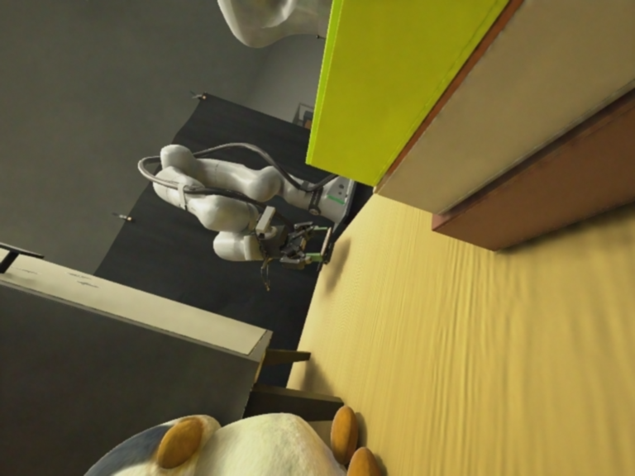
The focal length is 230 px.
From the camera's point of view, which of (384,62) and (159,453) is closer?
(384,62)

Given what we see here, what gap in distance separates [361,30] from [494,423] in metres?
0.164

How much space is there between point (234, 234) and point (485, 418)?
647mm

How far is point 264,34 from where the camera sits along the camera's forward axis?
394 millimetres

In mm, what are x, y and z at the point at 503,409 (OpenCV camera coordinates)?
(84, 78, 102)

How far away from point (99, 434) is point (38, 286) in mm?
204

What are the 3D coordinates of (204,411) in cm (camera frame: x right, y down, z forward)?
(-12.0, 18.4, 24.0)

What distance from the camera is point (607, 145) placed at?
68 millimetres

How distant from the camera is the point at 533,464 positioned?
86 millimetres

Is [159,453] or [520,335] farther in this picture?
[159,453]

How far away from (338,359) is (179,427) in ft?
0.762

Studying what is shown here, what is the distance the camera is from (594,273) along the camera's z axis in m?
0.087

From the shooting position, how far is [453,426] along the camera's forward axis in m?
0.124

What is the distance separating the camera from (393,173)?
0.107 meters

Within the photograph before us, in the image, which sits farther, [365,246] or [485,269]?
[365,246]

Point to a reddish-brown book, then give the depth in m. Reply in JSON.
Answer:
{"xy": [589, 181], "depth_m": 0.079}

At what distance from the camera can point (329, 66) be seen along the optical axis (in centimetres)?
7.4

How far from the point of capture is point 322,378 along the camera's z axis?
1.376 ft
